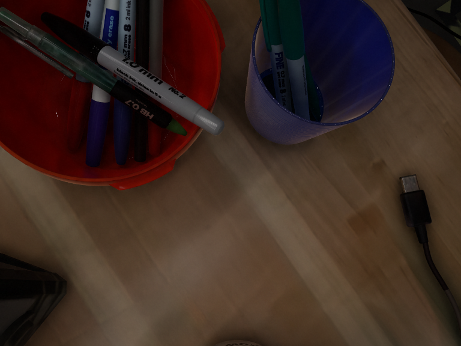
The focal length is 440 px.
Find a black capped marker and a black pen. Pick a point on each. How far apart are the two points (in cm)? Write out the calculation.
Black capped marker: pixel (158, 87), depth ≈ 24.2 cm
Black pen: pixel (144, 12), depth ≈ 26.2 cm
Difference across the image ≈ 5.0 cm
Depth difference = 26.2 - 24.2 = 2.0 cm
Total distance = √(difference across the image² + depth difference²) = √(5.0² + 2.0²) = 5.4 cm
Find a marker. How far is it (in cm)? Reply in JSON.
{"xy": [302, 111], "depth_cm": 29.8}
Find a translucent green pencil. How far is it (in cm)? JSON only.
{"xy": [108, 82], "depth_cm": 26.9}
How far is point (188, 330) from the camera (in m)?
0.31
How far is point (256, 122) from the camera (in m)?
0.31
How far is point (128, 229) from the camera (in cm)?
31.2
